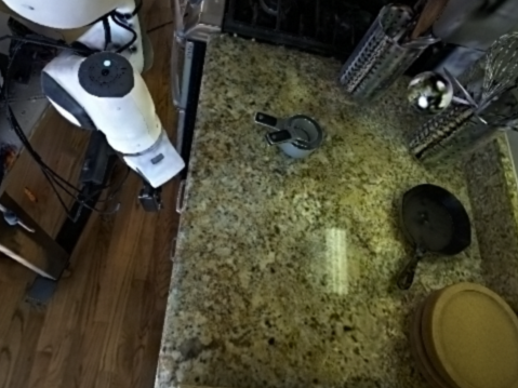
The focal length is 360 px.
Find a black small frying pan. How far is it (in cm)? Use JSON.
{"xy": [434, 218], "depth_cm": 78.6}
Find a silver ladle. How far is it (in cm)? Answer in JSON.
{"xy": [427, 91], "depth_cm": 63.1}
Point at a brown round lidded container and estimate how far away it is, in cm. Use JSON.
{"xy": [490, 357], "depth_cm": 62.2}
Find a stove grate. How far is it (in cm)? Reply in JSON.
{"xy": [236, 26], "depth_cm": 85.6}
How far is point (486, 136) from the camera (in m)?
0.706
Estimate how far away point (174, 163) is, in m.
0.578
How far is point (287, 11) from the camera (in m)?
0.954
